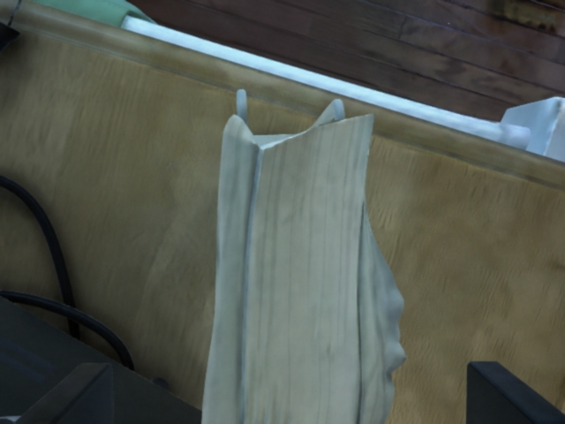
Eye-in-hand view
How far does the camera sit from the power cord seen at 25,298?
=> approx. 29.3cm
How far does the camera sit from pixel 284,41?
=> approx. 119.7cm
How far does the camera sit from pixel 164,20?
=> approx. 118.9cm
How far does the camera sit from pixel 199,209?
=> approx. 30.9cm
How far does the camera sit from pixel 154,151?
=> approx. 30.6cm
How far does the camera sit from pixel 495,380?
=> approx. 11.6cm
